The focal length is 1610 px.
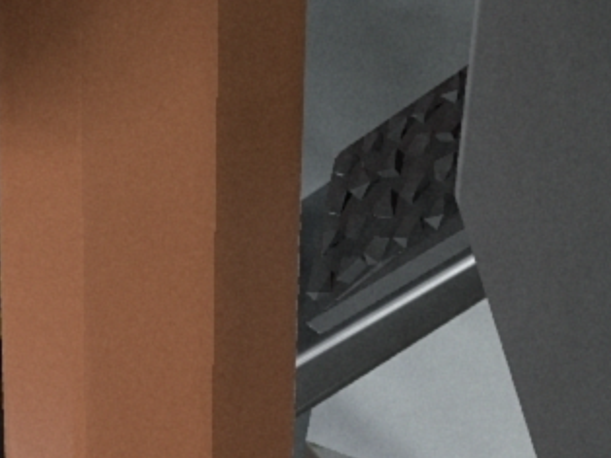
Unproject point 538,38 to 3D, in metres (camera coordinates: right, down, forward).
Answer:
(0.011, -0.009, 0.075)

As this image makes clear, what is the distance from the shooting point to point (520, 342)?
0.080m

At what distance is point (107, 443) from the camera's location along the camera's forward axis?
0.090m

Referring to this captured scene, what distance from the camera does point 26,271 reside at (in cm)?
9.0

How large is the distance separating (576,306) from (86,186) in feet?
0.093

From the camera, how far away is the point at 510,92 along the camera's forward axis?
3.20 inches

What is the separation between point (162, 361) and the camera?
89 mm

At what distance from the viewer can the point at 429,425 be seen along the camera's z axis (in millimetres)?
444

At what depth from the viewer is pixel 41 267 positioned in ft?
0.291

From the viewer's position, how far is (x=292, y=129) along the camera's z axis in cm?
8.9

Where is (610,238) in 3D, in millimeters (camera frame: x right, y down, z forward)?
(12, 0, 64)

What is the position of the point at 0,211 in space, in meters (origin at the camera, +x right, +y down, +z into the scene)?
(-0.017, -0.001, 0.090)

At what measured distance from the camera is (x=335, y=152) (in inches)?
11.56
